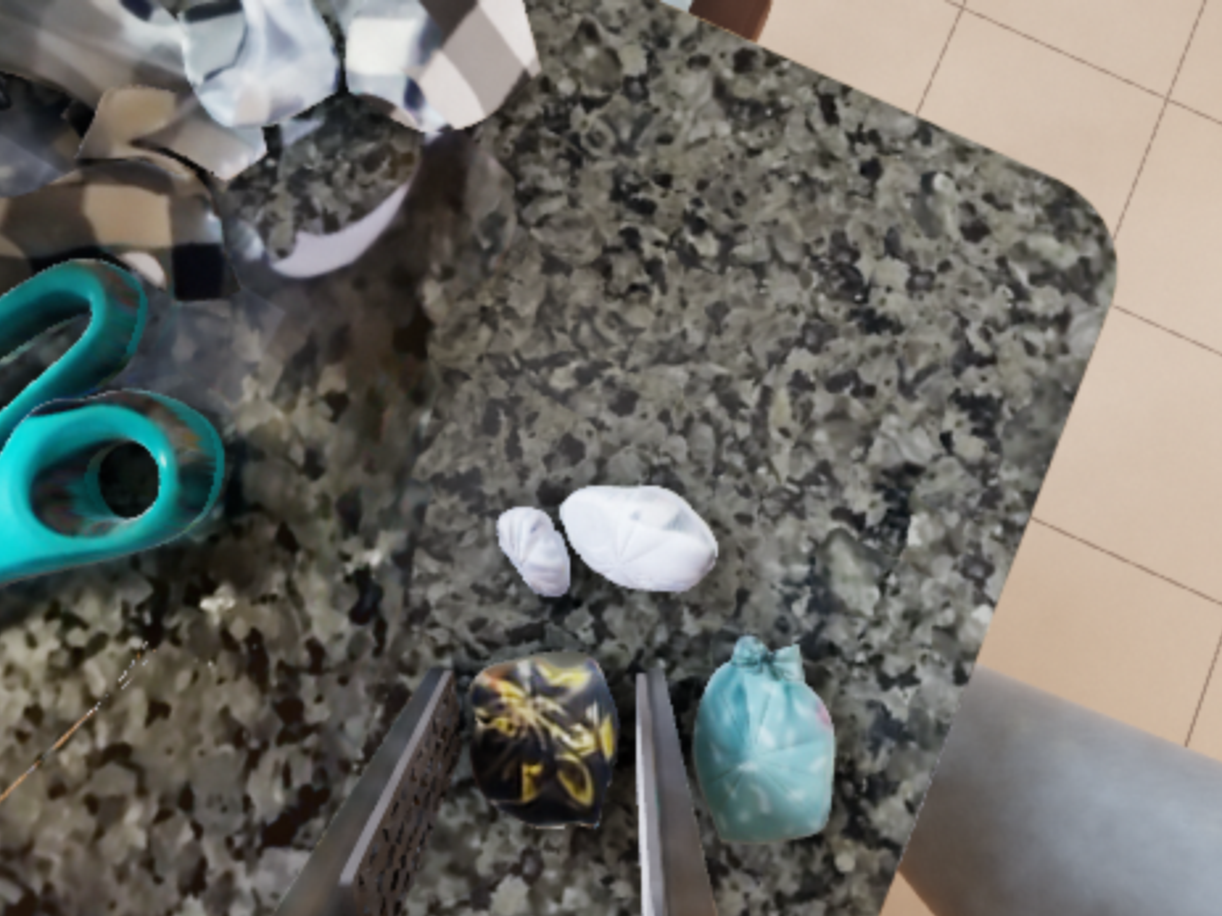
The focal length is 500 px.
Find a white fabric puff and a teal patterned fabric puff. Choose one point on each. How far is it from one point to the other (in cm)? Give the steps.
White fabric puff: pixel (640, 555), depth ≈ 11.8 cm
Teal patterned fabric puff: pixel (777, 721), depth ≈ 11.7 cm
Offset in the image plane ≈ 5.0 cm
Depth offset = 11.8 − 11.7 = 0.1 cm
Distance = √(offset in the image plane² + depth offset²) = √(5.0² + 0.1²) = 5.0 cm
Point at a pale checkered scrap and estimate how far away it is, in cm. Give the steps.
Position in the image: (286, 67)
Edges: (187, 72), (334, 48)
Apparent size = √((334 − 187)² + (72 − 48)²) = 149 px
True size ≈ 3.9 cm
Depth = focal length × true size / apparent size = 500 × 3.9 / 149 = 13.1 cm
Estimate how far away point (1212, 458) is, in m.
0.949
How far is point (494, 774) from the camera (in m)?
0.125
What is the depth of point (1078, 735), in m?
0.280
